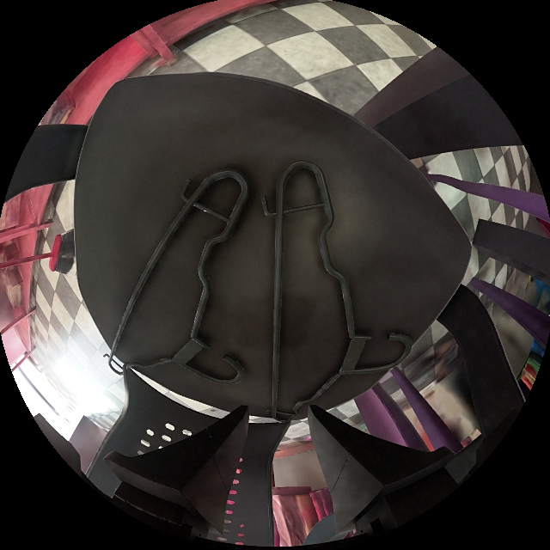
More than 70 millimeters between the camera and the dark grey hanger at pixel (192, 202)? Yes
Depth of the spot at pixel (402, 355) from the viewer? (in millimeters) 184 millimeters
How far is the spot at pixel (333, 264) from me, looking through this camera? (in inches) 6.3 inches
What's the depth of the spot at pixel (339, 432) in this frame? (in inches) 2.1 inches
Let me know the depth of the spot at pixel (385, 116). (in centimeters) 24.8 centimeters
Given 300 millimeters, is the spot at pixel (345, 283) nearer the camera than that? Yes
